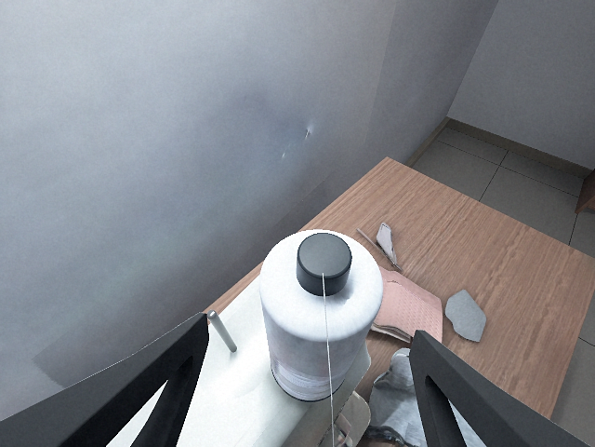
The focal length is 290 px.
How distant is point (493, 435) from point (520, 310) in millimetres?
545

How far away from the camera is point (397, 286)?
0.470m

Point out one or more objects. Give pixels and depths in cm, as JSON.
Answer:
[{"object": "grey offcut", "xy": [465, 318], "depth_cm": 46.1}, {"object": "white packet", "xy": [383, 237], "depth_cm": 55.3}, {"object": "white thread cone", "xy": [346, 295], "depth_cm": 9.7}]

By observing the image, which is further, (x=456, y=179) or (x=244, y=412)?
(x=456, y=179)

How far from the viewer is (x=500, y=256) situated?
0.547 m

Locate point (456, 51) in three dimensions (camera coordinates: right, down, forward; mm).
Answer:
(759, -817, 1367)

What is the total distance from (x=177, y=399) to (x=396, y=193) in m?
0.629

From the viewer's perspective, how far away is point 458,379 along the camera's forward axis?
0.246ft

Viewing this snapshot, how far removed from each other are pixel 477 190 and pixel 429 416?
1.909 meters

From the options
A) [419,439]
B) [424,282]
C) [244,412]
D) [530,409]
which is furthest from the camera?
[424,282]

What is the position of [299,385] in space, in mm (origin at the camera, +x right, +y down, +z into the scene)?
(1, 80, 142)

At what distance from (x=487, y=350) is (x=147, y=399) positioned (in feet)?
1.709

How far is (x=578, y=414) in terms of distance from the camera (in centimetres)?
101.2

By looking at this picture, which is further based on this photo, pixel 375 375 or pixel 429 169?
pixel 429 169

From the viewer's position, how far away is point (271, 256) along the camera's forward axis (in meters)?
0.108

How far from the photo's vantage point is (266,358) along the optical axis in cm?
18.9

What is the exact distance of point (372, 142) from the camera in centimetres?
106.6

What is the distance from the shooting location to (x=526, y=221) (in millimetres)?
1546
